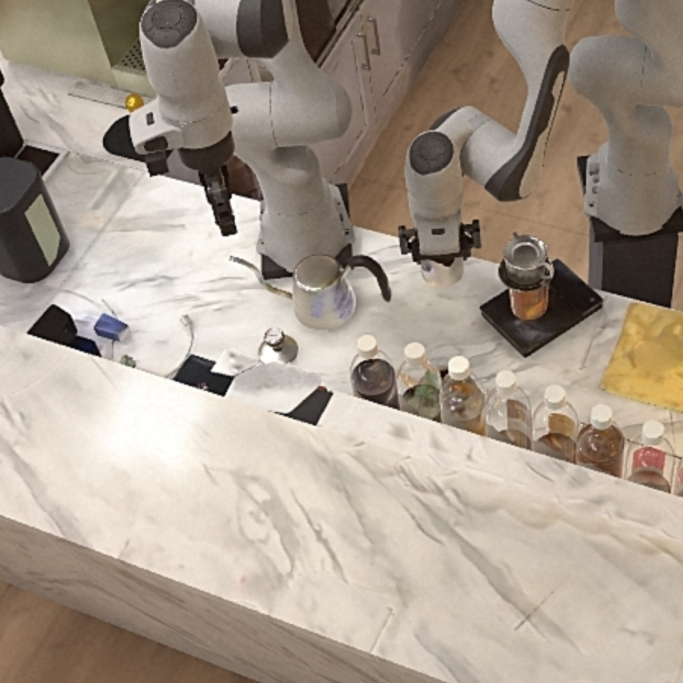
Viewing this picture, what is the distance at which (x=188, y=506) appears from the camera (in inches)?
75.15

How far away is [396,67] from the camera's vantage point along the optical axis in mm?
3758

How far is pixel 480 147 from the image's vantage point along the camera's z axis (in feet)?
6.553

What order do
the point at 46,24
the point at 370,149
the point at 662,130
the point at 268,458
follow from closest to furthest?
the point at 268,458 → the point at 662,130 → the point at 46,24 → the point at 370,149

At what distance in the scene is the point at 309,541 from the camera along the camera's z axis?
184.7cm

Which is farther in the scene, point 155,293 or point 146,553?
point 155,293

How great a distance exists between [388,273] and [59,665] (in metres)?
1.224

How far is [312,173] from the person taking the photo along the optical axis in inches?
89.31

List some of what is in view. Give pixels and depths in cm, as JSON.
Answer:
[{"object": "yellow mat", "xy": [656, 373], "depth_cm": 220.2}, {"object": "black rounded cylinder", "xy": [31, 227], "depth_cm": 241.9}, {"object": "steel gooseneck kettle", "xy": [327, 280], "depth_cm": 229.0}, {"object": "steel coffee filter", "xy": [536, 276], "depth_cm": 218.6}, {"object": "black scale", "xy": [565, 291], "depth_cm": 230.7}]

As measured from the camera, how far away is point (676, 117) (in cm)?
372.0

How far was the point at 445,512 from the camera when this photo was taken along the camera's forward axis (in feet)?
6.056

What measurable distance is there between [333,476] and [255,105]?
64.5cm

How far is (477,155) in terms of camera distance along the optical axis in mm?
2000

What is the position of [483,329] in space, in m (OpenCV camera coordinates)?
(0.253, -0.021, 2.308)

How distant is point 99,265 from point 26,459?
0.616 metres

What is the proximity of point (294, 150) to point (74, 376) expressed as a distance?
54.6cm

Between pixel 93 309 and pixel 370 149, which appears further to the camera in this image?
pixel 370 149

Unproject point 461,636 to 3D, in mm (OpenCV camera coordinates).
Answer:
(159, 391, 1731)
